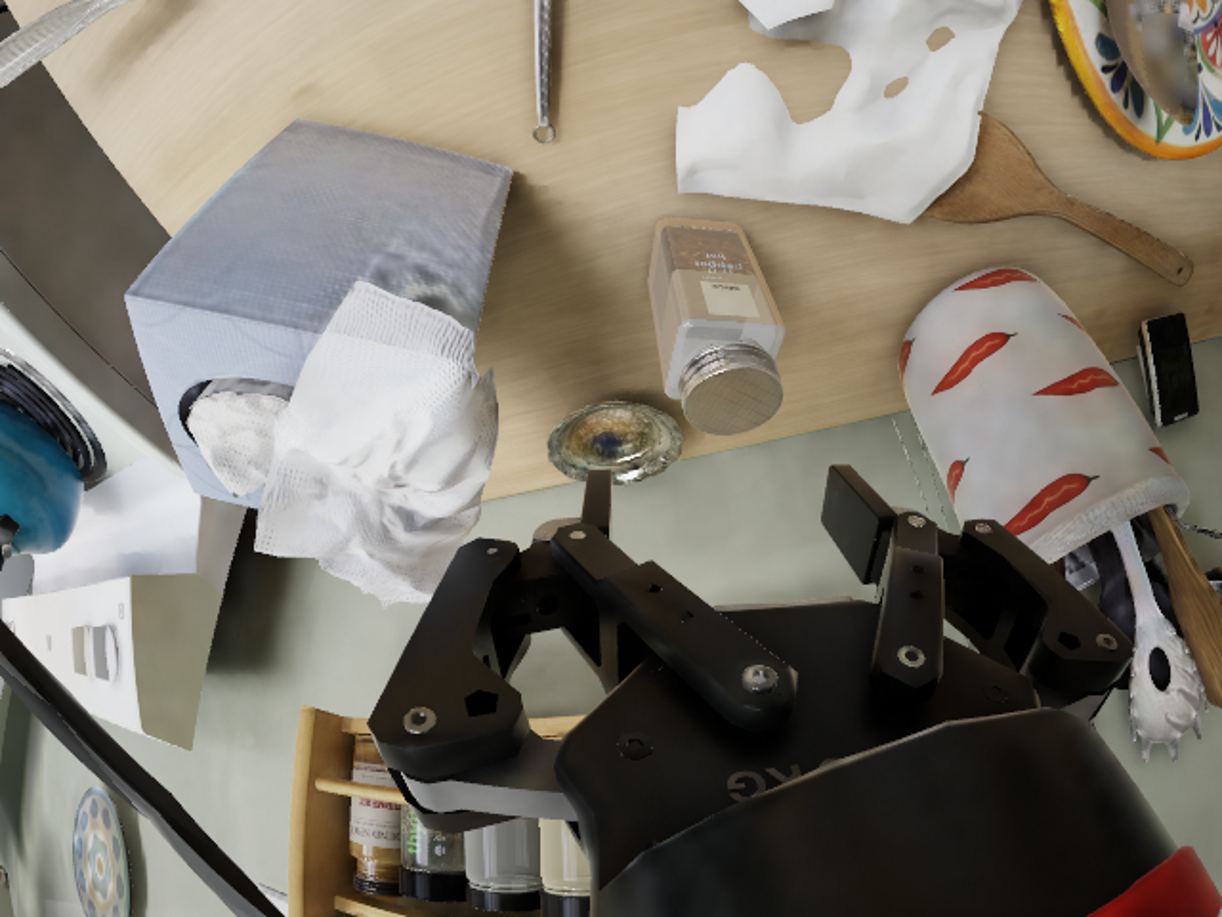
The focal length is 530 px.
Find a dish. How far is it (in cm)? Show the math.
Position in the image: (638, 444)
Opposite edges: (546, 444), (683, 444)
Span in the image = 683 - 546 = 137 px
Actual span ~ 9.1 cm
Depth = focal length * actual span / span in the image = 530 * 9.1 / 137 = 35.2 cm
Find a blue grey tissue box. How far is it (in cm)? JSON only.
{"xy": [379, 268], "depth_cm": 14.4}
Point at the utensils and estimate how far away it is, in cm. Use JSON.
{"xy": [1142, 705], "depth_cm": 18.4}
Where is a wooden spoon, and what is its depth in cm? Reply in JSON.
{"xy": [1014, 193], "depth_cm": 20.3}
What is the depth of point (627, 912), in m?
0.039
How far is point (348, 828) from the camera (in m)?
0.266
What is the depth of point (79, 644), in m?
0.298
